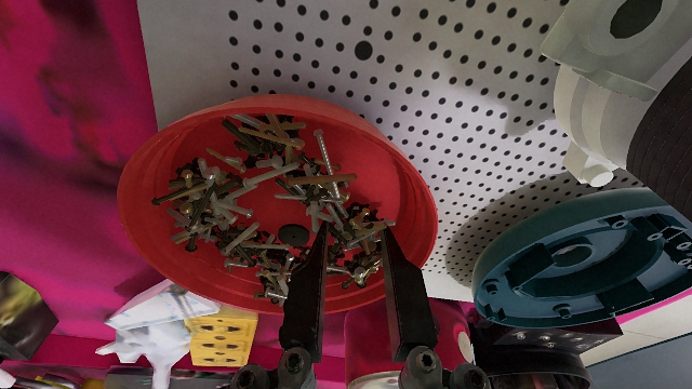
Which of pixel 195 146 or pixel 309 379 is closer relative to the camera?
pixel 309 379

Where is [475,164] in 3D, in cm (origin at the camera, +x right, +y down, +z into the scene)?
(5.9, -1.4, 12.5)

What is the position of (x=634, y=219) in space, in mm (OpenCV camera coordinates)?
(131, 12, 125)

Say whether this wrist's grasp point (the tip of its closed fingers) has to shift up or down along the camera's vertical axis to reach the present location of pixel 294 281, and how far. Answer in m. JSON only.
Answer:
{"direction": "down", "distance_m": 0.019}

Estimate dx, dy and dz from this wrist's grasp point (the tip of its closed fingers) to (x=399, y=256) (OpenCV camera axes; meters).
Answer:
(0.018, 0.012, -0.026)

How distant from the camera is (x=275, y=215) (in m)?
0.14

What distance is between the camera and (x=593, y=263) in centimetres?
17.5

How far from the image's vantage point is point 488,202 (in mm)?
142

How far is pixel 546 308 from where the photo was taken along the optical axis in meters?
0.19

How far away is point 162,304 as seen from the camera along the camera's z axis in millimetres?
187

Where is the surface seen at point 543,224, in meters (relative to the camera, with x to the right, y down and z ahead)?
(0.089, 0.013, 0.124)

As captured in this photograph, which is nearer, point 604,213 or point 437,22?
point 437,22

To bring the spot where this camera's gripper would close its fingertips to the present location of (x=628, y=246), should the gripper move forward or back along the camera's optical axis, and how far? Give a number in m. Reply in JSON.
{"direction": "forward", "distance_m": 0.023}

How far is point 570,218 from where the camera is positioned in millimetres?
118

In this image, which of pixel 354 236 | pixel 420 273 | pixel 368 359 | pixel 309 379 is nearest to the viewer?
pixel 309 379

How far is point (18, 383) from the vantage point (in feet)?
0.87

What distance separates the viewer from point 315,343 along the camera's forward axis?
0.09 meters

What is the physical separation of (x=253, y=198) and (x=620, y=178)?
17.8 cm

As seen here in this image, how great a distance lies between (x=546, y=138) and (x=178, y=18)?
5.70 inches

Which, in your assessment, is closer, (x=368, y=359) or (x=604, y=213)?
(x=604, y=213)

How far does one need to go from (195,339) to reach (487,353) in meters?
0.27

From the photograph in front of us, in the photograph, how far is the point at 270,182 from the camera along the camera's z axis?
129 mm

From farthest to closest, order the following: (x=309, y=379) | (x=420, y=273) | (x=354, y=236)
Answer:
(x=354, y=236), (x=420, y=273), (x=309, y=379)

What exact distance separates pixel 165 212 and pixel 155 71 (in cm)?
6.5

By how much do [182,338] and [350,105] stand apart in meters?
0.24

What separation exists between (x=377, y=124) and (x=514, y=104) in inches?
2.08

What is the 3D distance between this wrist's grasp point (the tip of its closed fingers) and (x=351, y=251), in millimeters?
37
